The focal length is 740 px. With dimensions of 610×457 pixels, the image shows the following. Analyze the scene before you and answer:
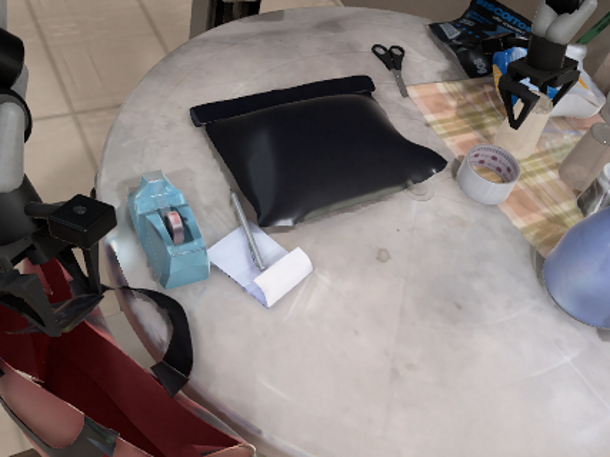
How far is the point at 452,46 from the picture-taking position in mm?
1351

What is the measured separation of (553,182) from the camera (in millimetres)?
1209

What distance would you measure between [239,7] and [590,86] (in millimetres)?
646

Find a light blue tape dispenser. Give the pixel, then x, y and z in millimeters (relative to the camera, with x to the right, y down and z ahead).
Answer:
(186, 267), at (-146, 49, 922)

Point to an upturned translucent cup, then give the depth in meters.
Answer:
(575,166), 1.186 meters

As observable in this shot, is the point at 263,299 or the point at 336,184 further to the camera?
the point at 336,184

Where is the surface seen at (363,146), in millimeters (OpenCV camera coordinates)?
(86, -120, 1082)

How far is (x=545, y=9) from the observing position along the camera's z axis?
1094mm

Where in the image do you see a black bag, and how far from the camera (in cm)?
(316, 150), 105.6 cm

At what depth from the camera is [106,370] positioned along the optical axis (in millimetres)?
1039

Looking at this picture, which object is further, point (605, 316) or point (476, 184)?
point (476, 184)

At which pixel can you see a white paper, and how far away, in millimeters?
(279, 277), 946 millimeters

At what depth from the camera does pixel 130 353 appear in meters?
1.234

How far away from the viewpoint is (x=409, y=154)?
43.48 inches

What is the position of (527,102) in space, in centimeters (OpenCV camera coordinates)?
(33.6, -19.1, 110.9)

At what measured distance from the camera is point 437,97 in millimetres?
1290

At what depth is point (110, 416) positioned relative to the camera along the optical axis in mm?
1091

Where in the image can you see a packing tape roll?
(482,152)

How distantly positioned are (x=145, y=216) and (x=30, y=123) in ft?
0.900

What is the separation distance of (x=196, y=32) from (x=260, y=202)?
1.888 ft

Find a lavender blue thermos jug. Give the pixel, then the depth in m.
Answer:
[593, 277], 0.975 m

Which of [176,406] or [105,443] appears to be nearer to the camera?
[105,443]

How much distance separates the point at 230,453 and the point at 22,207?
1.161 ft
